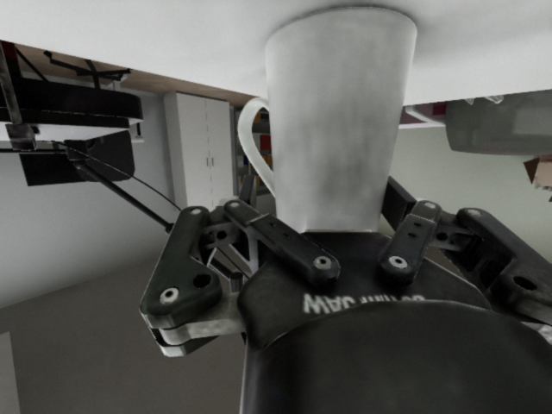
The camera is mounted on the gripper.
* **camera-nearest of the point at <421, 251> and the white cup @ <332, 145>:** The point at <421, 251>.
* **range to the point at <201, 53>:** 145 millimeters.
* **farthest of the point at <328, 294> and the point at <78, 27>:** The point at <78, 27>.
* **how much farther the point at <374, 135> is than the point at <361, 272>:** 34 millimeters.
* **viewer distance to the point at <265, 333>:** 61 millimeters.
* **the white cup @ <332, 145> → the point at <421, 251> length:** 62 millimeters.
